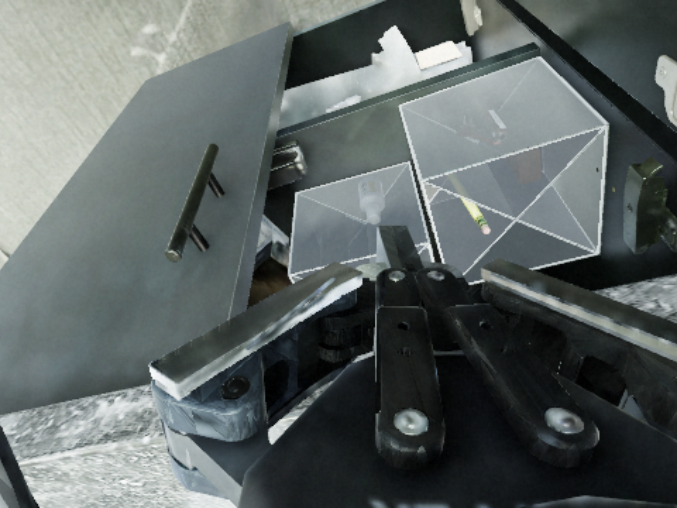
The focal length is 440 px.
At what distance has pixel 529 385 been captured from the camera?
0.082 metres

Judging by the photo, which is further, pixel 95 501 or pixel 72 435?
pixel 95 501

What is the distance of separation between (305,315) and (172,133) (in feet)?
1.795

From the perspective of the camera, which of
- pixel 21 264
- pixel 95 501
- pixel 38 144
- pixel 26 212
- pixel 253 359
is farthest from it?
pixel 26 212

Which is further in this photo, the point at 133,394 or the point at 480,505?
the point at 133,394

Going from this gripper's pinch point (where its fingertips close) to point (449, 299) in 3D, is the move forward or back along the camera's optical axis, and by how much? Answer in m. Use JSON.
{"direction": "back", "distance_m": 0.058}

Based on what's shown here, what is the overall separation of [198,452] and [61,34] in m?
1.077

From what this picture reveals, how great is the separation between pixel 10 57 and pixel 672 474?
3.961 ft

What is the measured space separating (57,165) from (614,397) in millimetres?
1274

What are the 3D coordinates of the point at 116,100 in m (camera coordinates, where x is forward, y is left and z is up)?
(0.975, 0.504, 0.347)

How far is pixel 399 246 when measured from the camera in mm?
150

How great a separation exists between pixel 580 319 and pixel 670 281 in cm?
12.0

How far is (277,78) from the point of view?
590 millimetres

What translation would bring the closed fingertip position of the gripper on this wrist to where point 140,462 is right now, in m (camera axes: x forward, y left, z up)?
(0.062, 0.128, -0.116)

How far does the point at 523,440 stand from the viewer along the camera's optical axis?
0.076 metres

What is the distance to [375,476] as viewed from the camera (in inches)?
2.82

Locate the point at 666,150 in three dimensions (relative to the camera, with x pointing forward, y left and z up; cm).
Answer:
(29.2, -21.2, 6.7)

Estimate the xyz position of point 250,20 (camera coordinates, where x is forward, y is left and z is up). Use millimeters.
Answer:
(872, 178, 468)

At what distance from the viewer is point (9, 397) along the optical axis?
0.306 metres

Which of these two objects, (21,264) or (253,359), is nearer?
(253,359)

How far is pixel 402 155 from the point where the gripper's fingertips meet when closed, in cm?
38.9

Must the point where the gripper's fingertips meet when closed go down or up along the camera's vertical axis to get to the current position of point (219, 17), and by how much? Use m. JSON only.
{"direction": "up", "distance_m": 0.469}

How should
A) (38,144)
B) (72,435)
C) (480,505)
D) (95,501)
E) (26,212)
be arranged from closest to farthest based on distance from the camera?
(480,505)
(72,435)
(95,501)
(38,144)
(26,212)

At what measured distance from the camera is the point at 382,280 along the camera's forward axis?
4.83 inches

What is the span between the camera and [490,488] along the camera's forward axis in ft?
0.231

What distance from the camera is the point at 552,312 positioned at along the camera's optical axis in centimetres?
11.2

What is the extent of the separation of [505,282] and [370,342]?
0.133ft
